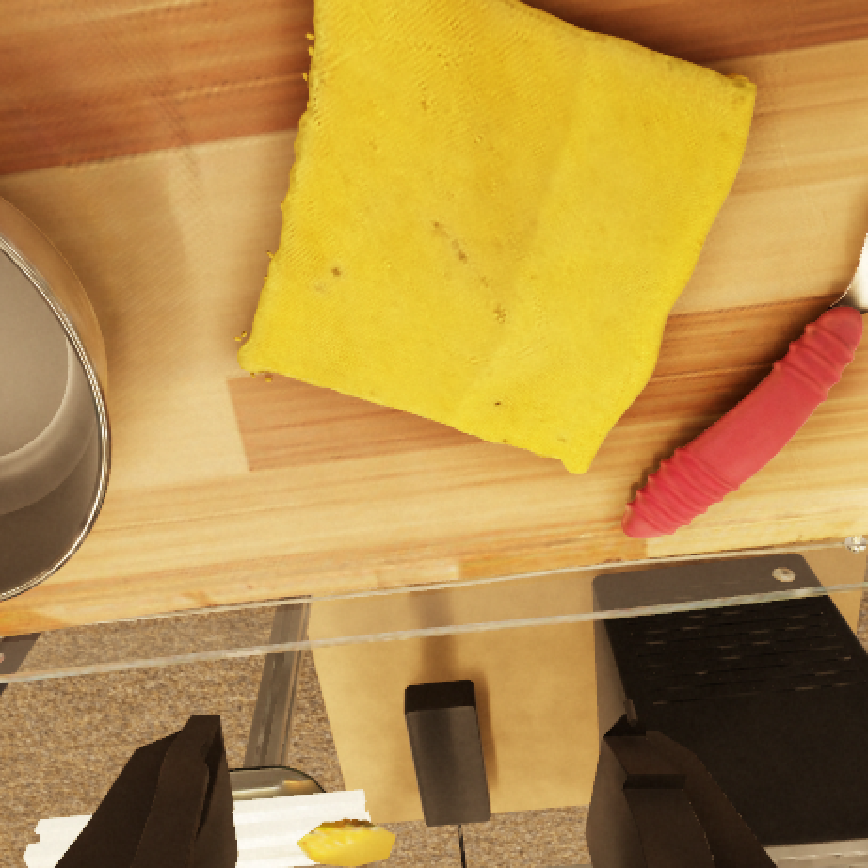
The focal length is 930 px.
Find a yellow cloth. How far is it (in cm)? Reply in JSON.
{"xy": [578, 198], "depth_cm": 22.1}
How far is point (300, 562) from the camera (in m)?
0.29
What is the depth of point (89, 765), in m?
1.07
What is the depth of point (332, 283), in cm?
23.3
